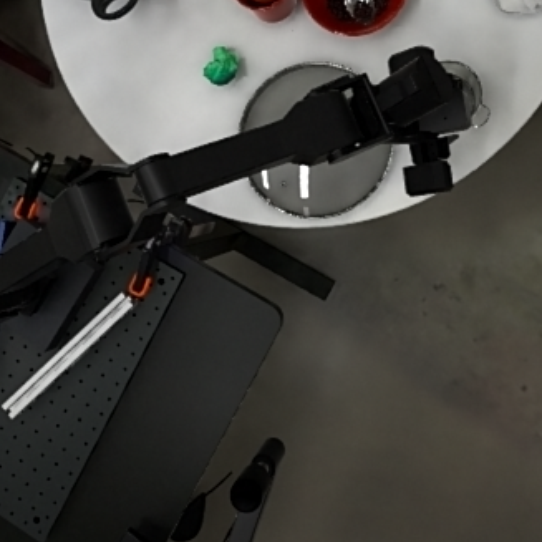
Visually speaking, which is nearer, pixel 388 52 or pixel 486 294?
pixel 388 52

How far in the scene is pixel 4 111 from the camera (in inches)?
73.97

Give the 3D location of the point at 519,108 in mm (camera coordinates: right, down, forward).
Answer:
(372, -242, 819)

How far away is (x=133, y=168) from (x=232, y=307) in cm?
36.7

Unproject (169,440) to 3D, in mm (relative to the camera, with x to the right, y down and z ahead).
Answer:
(-142, 239, 941)

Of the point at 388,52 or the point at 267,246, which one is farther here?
the point at 267,246

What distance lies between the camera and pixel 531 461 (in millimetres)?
1600

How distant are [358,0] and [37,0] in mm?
1373

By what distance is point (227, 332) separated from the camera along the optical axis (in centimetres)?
89.6

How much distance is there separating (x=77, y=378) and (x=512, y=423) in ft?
3.826

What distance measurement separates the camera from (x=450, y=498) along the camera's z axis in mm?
1663

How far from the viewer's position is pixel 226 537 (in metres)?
1.818

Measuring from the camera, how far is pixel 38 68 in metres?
1.774

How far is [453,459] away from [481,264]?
531 millimetres

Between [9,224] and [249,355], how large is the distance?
41.1cm

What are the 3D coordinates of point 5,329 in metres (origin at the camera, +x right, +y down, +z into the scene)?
(-0.394, 0.078, 0.965)

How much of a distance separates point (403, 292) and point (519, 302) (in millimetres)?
312

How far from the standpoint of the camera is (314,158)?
59.0cm

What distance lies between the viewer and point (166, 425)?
0.939m

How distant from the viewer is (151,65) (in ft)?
3.129
